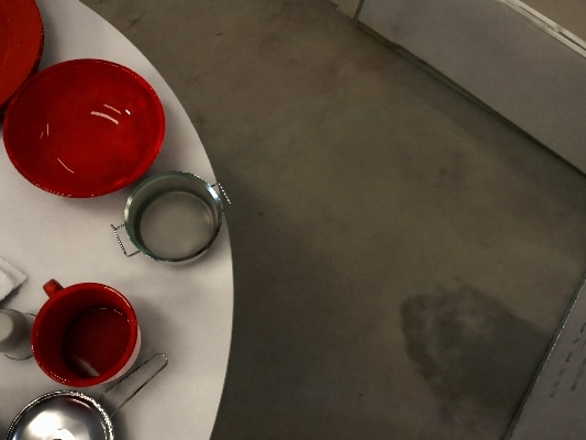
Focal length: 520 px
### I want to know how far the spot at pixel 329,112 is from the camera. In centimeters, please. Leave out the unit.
151.4

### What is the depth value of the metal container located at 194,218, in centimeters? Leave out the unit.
57.7

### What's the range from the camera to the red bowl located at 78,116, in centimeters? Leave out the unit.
58.8

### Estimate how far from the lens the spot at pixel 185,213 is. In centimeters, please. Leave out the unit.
57.8

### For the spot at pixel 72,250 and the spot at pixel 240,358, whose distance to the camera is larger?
spot at pixel 240,358

